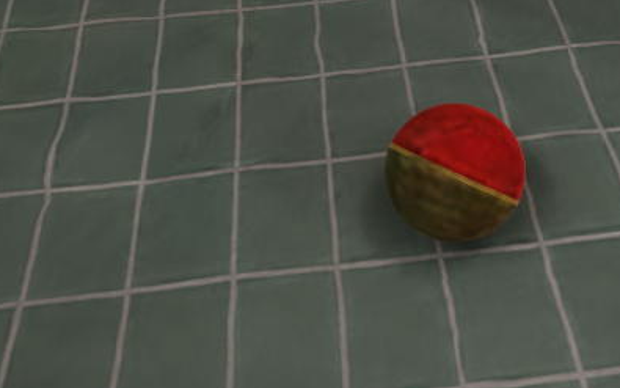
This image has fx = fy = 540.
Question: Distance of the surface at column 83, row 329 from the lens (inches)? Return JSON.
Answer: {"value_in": 8.1}

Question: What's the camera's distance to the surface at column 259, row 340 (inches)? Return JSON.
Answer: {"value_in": 7.5}

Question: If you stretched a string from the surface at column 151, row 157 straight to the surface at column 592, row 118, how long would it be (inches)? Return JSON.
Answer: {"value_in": 7.3}

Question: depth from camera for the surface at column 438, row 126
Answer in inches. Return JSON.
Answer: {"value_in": 6.6}

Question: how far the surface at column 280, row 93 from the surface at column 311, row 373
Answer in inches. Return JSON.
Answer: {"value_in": 4.7}

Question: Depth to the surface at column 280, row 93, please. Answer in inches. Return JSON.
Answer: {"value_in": 9.5}

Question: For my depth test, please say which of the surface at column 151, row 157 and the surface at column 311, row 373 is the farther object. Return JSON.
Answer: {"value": "surface at column 151, row 157"}

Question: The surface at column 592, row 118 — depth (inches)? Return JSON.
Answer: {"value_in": 8.3}

